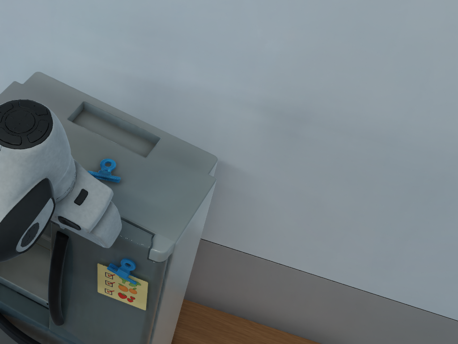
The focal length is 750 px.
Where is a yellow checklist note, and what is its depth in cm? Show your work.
Position in the image: (116, 287)
Endpoints: (97, 277), (147, 296)
Span in the image = sqrt((147 - 97)^2 + (296 - 277)^2) = 53 px
True span ≈ 8.4 cm
Distance = focal length * true span / span in the image = 750 * 8.4 / 53 = 118.9 cm
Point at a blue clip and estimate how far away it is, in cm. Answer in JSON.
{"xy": [125, 273], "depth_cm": 114.4}
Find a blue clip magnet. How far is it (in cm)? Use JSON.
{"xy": [104, 173], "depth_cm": 115.4}
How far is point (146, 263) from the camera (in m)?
1.12
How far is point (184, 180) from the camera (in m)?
1.19
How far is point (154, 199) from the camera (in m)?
1.15
